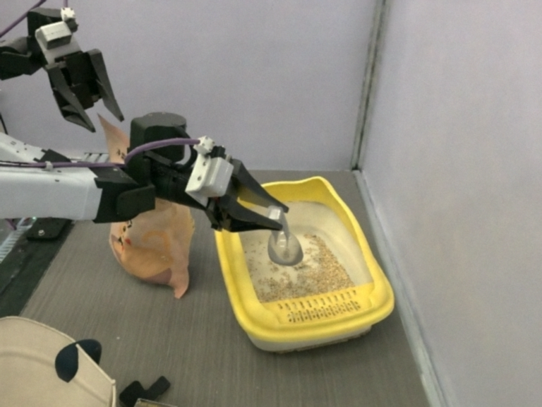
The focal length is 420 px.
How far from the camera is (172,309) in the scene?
792 mm

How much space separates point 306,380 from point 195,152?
406 millimetres

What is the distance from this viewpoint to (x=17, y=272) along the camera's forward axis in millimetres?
854

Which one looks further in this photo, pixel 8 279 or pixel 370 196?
pixel 370 196

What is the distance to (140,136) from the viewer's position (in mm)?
538

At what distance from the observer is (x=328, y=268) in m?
0.882

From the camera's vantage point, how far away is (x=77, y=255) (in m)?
0.907

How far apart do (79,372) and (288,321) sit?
327 millimetres

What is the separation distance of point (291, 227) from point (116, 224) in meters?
0.386

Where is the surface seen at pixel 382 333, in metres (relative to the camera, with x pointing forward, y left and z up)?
(0.761, -0.203, -0.235)

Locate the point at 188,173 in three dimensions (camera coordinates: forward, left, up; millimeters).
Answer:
(579, 114, 41)

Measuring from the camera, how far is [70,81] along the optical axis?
29.58 inches

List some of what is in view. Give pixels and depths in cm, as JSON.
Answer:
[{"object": "clear plastic scoop", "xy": [285, 247], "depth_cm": 70.0}]

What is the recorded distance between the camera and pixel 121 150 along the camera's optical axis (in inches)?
31.25

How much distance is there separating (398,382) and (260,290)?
0.981 feet

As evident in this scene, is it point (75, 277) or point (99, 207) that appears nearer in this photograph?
point (99, 207)

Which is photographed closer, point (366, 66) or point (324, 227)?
point (324, 227)

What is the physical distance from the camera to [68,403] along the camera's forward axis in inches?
17.04
